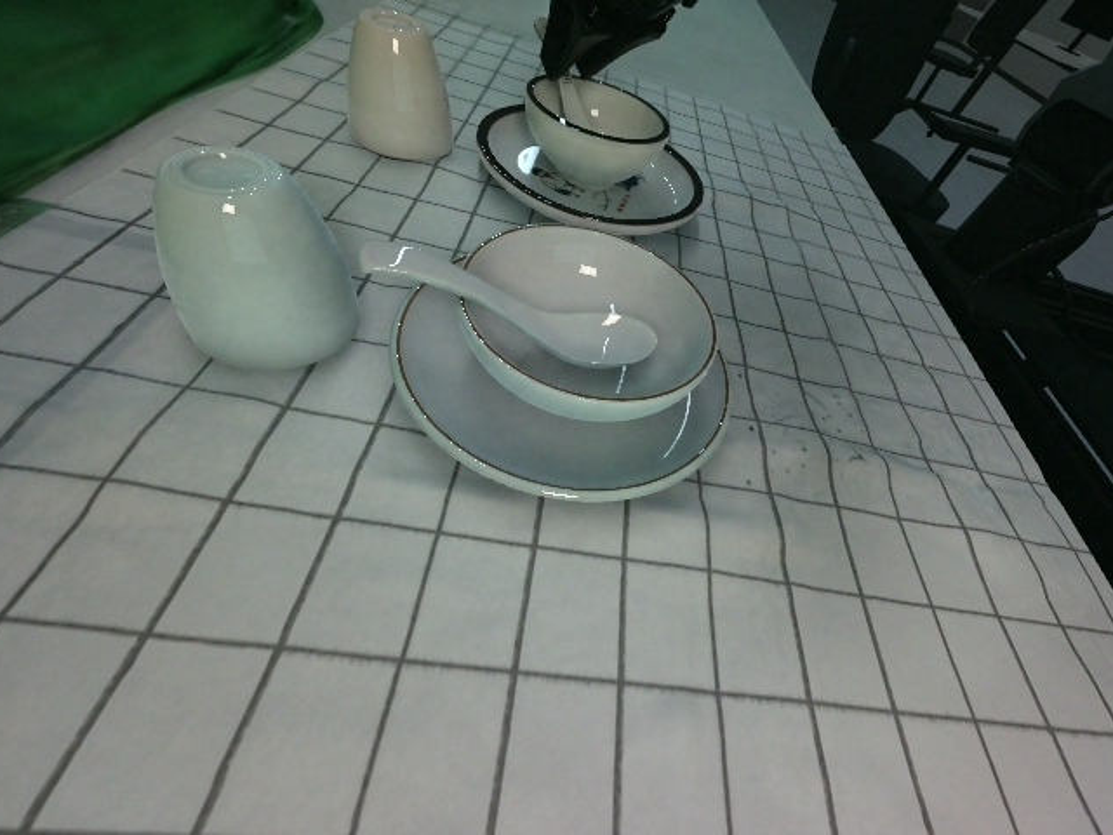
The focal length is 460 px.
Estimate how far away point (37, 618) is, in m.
0.141
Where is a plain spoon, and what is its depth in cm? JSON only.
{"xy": [616, 350], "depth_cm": 24.9}
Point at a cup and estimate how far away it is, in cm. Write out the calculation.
Position in the image: (411, 94)
Opposite edges: (346, 89), (443, 80)
Span in the image = √((443 − 346)² + (89 − 80)²) = 97 px
Actual span ≈ 6.6 cm
Distance from the camera = focal length × actual span ÷ span in the image = 460 × 6.6 ÷ 97 = 31.3 cm
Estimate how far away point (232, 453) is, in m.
0.185
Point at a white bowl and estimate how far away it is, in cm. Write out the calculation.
Position in the image: (595, 153)
Opposite edges: (525, 112), (657, 156)
Span in the image = √((657 − 525)² + (156 − 112)²) = 139 px
Actual span ≈ 10.0 cm
Distance from the camera = focal length × actual span ÷ span in the image = 460 × 10.0 ÷ 139 = 33.1 cm
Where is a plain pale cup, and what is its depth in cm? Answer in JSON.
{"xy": [233, 242], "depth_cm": 17.2}
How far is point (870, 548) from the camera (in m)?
0.236
